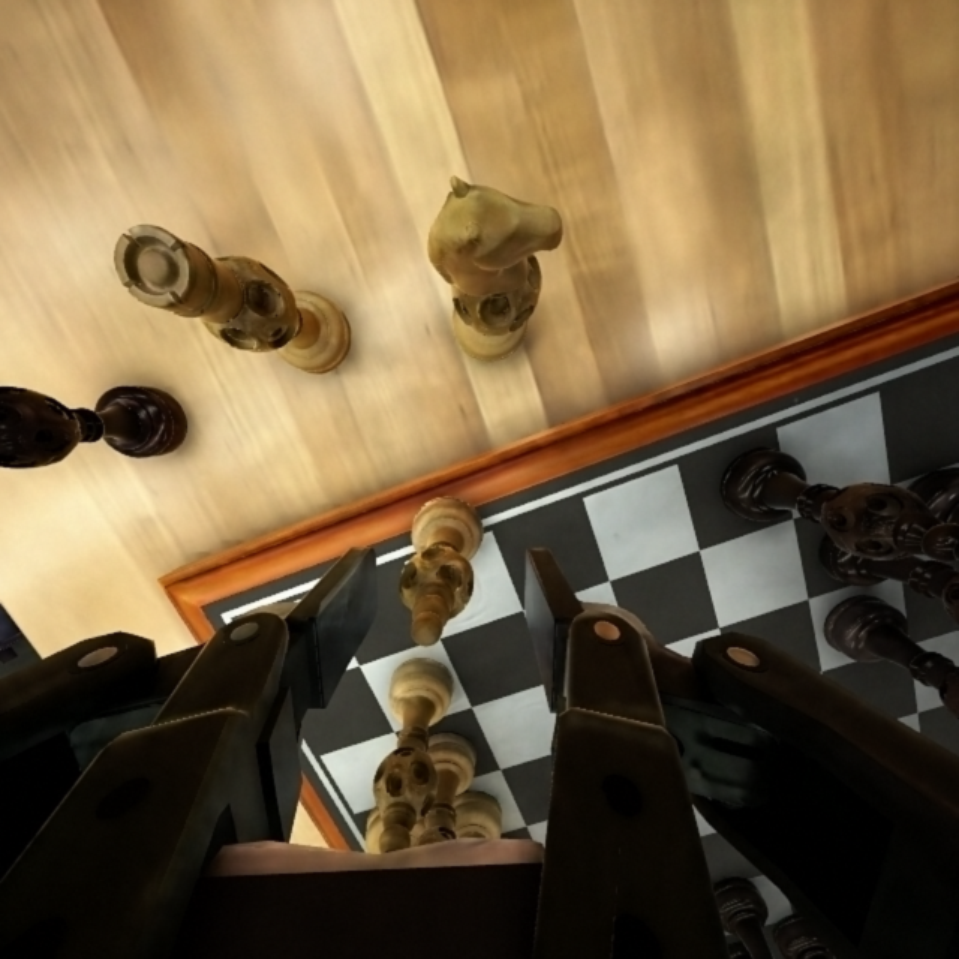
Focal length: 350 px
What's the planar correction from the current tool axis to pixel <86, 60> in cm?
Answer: 13.4 cm left, 17.2 cm up
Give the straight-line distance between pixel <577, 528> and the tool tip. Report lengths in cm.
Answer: 6.2 cm
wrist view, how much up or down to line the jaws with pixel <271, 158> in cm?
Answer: 14.3 cm up
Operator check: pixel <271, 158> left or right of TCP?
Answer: left
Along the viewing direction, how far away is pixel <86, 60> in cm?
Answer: 12.5 cm
